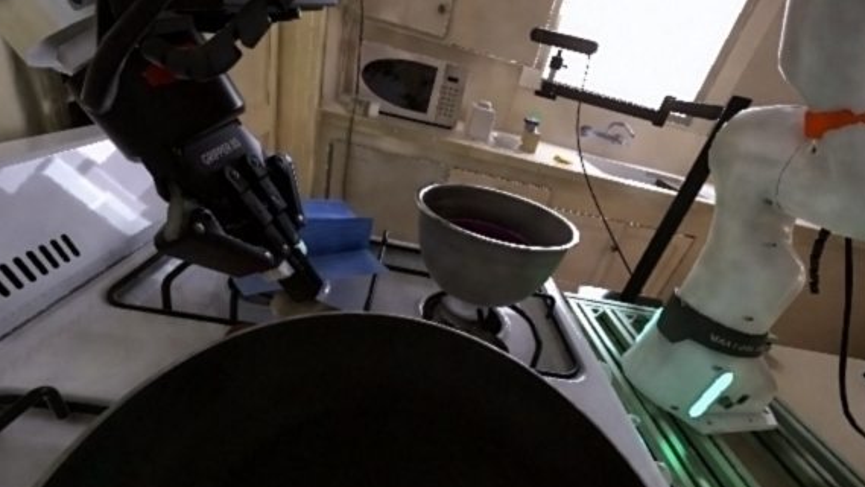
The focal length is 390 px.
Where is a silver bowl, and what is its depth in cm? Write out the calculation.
Position in the image: (505, 283)
Endpoints: (418, 225), (555, 270)
Size in pixels = sqrt((555 - 418)^2 + (270 - 225)^2) = 144 px
Physical size: about 14.3 cm
Depth = focal length * physical size / size in pixels = 390 * 14.3 / 144 = 38.7 cm
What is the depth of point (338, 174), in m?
1.602
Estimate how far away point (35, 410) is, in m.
0.248
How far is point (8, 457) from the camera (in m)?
0.237
